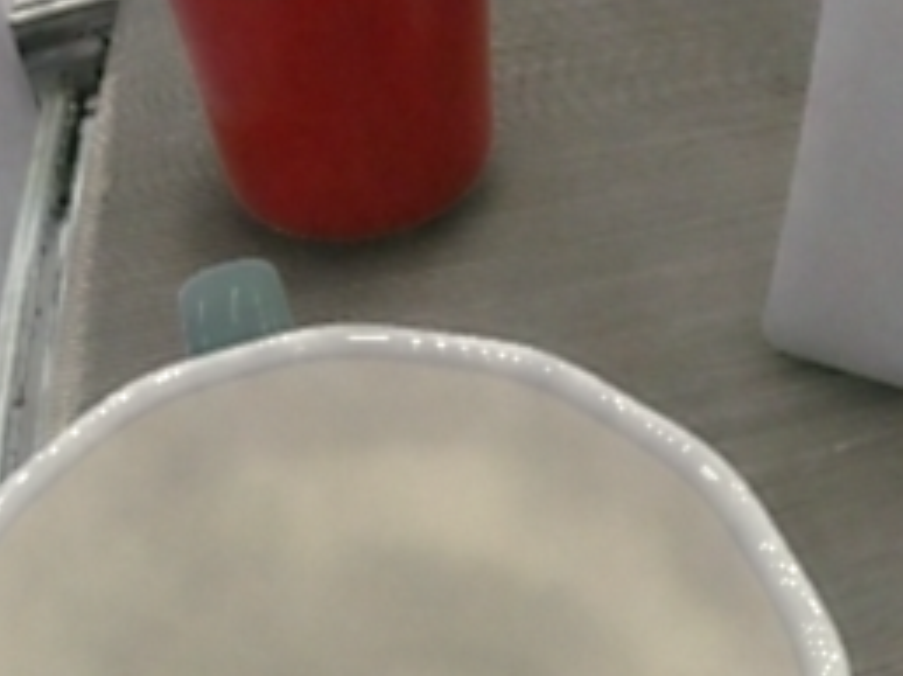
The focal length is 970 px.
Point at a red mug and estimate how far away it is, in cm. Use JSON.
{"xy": [320, 47], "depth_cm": 22.4}
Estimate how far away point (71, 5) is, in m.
0.415
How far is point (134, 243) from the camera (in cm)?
29.1
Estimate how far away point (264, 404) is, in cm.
10.1
